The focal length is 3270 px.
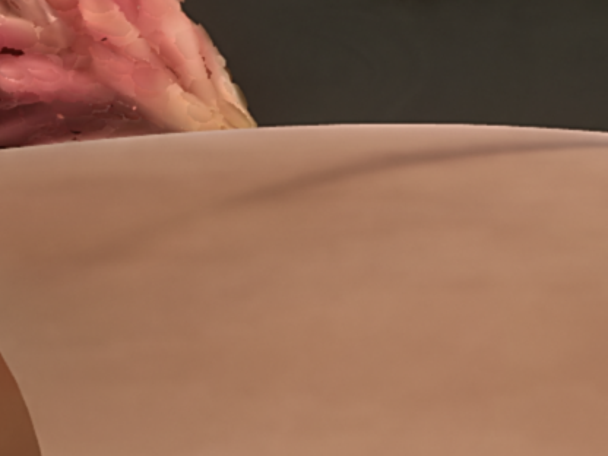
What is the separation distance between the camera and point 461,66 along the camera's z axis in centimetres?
80.6

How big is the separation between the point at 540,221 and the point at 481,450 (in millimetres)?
60

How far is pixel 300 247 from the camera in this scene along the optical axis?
551 millimetres

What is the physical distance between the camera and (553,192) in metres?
0.582

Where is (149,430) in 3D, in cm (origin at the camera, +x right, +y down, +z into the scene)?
(-2.4, 3.2, 51.2)

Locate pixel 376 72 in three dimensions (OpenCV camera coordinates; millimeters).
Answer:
(18, -38, 800)

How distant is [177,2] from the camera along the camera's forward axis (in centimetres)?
74.9

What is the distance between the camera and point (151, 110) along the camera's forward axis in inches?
29.36

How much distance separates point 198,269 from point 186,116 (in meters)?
0.202

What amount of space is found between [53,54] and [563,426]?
0.245 m

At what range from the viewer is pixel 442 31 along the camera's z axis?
0.818m

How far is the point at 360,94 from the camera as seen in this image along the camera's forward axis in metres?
0.791

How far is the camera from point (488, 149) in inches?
23.45
